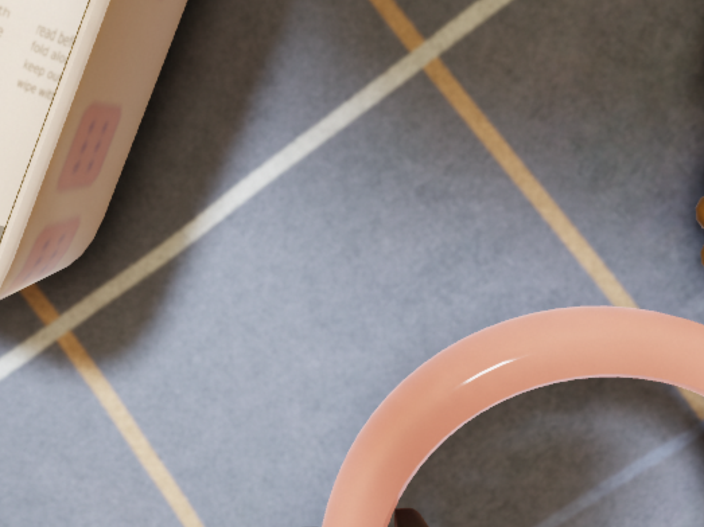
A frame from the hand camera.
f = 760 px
Between the surface at (311, 422) and the pink bangle at (392, 451), which is at greater depth? Answer: surface at (311, 422)
Can you tell how far the surface at (610, 123) is from the camera, in mm? Digits only. Answer: 150
Out of the surface at (621, 250) and the surface at (69, 78), which one is the farther away? Answer: surface at (621, 250)
Guess how far the surface at (214, 304) is from the lens. Use mm. Digits only. Answer: 155
